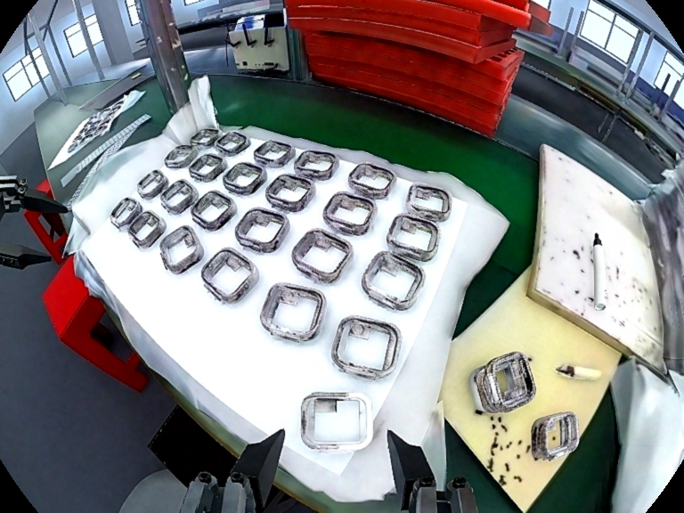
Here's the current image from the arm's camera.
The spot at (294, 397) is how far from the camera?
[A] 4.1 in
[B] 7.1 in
[B]
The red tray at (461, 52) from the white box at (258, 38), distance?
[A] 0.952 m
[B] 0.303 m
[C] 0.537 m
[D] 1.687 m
[C]
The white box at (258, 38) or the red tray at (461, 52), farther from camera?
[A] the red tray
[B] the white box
[B]
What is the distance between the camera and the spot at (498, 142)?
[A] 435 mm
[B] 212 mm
[A]
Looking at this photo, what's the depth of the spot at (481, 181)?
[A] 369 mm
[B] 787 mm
[A]
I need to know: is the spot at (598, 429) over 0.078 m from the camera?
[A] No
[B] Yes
[B]
